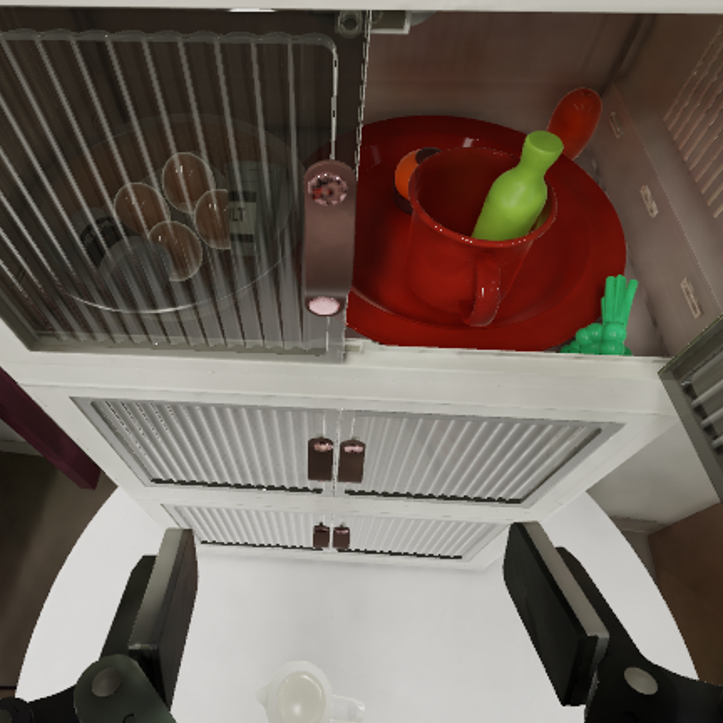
1. Give the depth of the green bottle @ [512, 208] relative to the camera.
The green bottle @ [512, 208] lies at roughly 0.323 m from the camera.
2. What's the depth of the red mug @ [452, 196] in this frame?
The camera is separated from the red mug @ [452, 196] by 0.389 m.
3. Compared to the spot at pixel [338, 290], how much farther from the lens is the toy broccoli @ [608, 340]?
Measured from the camera, the toy broccoli @ [608, 340] sits behind the spot at pixel [338, 290] by 0.105 m.
4. what's the real distance the spot at pixel [521, 42] to the translucent jug @ [283, 700]
The real-world distance between the spot at pixel [521, 42] and the translucent jug @ [283, 700] is approximately 0.800 m.
5. If I'm looking through this camera, how far away is the translucent jug @ [283, 700]?
The camera sees the translucent jug @ [283, 700] at a depth of 0.723 m.
6. Between the spot at pixel [586, 417] and the spot at pixel [419, 631], how much farther out is the latter?
Along the optical axis, the spot at pixel [419, 631] is offset behind the spot at pixel [586, 417] by 0.402 m.
